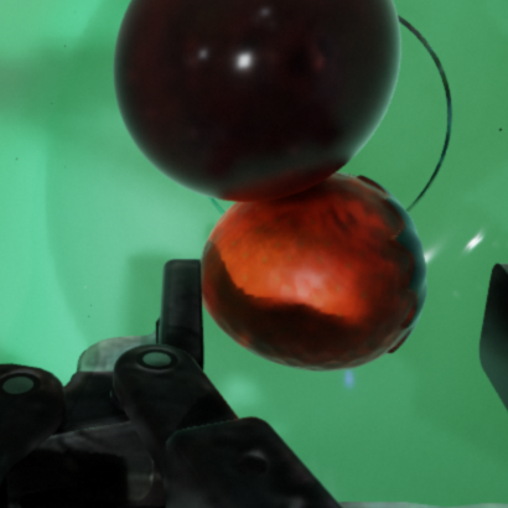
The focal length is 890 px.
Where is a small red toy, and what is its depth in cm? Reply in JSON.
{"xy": [330, 274], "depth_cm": 16.7}
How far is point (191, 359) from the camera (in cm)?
12.5
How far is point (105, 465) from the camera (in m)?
0.121
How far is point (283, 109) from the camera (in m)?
0.147
